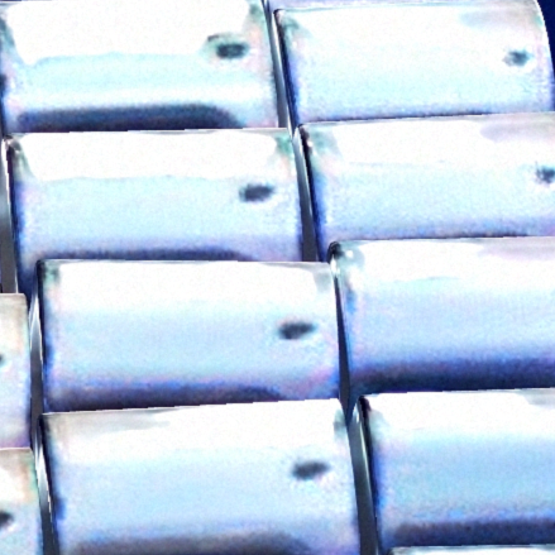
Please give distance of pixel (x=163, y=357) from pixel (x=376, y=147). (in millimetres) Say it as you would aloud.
Seventy-six millimetres.

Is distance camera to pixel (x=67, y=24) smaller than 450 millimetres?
No.

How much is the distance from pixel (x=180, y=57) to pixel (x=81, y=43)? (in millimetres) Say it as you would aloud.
Twenty-three millimetres.

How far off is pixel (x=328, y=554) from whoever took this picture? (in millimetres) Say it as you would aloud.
Five hundred eighty-one millimetres.

